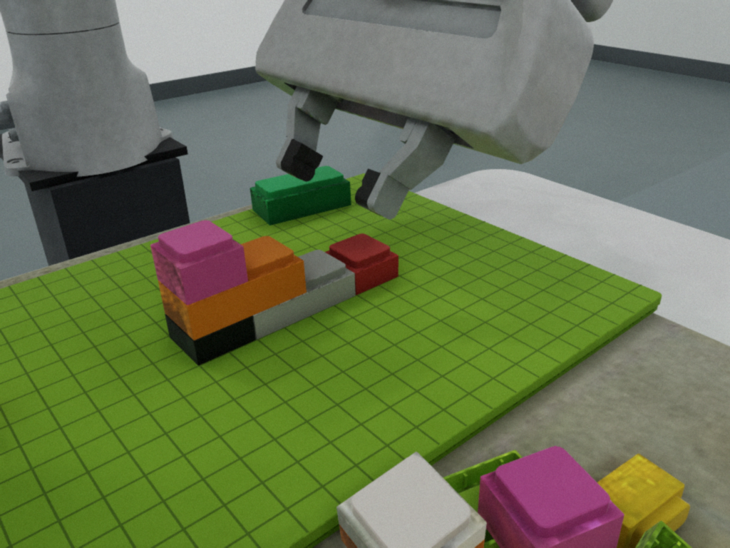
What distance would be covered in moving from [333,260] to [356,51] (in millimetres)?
109

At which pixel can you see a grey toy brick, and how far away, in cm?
[319, 294], 34.2 cm

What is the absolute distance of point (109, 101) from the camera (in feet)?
2.225

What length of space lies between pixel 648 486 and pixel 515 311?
12.8 cm

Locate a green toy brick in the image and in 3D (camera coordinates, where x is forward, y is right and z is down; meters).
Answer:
(301, 203), at (0.448, -0.044, -0.049)

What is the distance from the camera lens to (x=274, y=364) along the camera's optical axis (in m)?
0.307

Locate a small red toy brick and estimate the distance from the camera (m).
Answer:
(379, 263), 0.363 m

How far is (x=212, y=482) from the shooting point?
245 mm

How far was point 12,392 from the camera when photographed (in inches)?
11.58

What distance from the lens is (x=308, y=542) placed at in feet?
0.741

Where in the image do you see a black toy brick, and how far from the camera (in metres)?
(237, 332), 0.316 metres

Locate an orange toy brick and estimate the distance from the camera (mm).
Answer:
(269, 267), 317 mm

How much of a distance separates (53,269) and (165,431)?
0.648 feet

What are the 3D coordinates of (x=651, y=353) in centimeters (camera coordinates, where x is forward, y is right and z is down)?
(32.4, 14.2, 3.9)

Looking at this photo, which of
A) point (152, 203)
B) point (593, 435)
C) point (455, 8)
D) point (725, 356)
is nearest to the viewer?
point (593, 435)

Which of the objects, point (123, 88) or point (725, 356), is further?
point (123, 88)

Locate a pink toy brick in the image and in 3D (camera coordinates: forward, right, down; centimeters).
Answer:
(201, 245), at (29.1, -7.3, -1.3)

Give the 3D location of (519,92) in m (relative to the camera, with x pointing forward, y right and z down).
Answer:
(0.257, 0.061, -0.072)

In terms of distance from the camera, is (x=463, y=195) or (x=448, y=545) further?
(x=463, y=195)

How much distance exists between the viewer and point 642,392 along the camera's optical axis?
0.979 ft

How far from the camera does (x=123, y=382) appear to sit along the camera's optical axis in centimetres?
29.8

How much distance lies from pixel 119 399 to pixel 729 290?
0.408m

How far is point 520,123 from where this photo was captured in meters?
0.262
